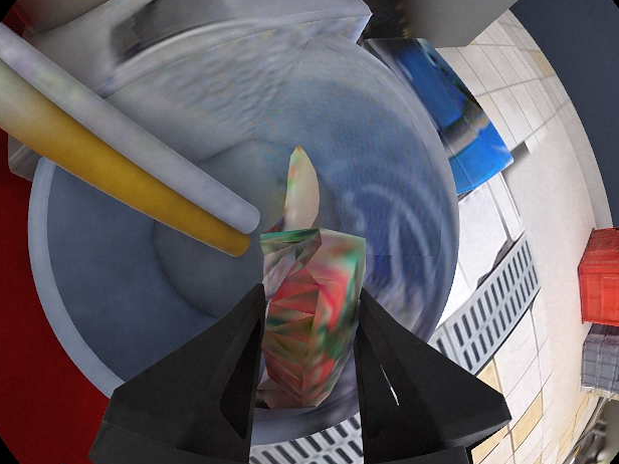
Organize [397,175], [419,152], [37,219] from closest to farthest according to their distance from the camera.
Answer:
[37,219] < [419,152] < [397,175]

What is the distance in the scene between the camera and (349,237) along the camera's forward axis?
8.8 centimetres

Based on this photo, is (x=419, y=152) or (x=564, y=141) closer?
(x=419, y=152)

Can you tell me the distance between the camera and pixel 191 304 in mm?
268

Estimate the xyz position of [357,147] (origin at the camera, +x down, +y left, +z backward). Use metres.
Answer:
(-0.085, -0.047, -0.247)

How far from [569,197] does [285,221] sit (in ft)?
4.053

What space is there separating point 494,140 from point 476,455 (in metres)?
0.879

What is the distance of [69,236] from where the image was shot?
0.425ft

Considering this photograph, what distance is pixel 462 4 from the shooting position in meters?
0.363

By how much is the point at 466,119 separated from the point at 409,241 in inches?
12.82

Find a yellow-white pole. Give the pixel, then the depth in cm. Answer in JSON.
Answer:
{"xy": [44, 131], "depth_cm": 7.2}

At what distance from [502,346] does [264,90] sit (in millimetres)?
764

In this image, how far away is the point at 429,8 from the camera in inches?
14.33

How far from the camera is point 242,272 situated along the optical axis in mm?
286

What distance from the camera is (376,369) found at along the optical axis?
3.43 inches

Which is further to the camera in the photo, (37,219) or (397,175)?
(397,175)

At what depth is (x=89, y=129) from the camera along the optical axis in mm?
97

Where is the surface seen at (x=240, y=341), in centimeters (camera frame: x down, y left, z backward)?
(3.2, 2.0, -7.0)

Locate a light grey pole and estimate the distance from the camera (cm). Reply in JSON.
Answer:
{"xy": [73, 93], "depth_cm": 8.1}
